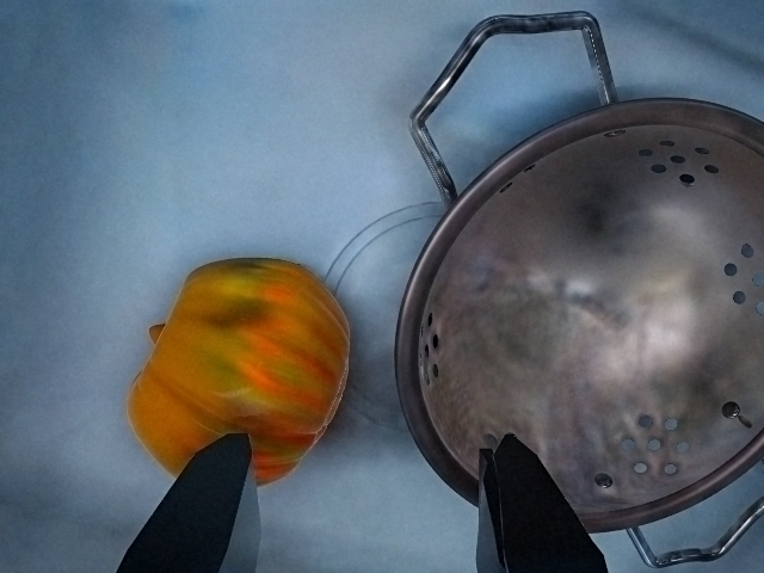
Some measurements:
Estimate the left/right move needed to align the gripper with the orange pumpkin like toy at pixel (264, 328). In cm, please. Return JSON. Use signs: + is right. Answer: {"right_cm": -2.3}
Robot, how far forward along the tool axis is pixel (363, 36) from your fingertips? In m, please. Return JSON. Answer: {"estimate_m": 0.051}
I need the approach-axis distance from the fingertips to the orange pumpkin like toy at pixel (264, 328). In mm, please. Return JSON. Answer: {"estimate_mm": 19}
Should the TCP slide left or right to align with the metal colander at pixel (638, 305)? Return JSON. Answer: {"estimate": "right"}
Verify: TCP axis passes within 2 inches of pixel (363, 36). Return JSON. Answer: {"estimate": false}
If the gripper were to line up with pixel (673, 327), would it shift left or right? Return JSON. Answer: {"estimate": "right"}
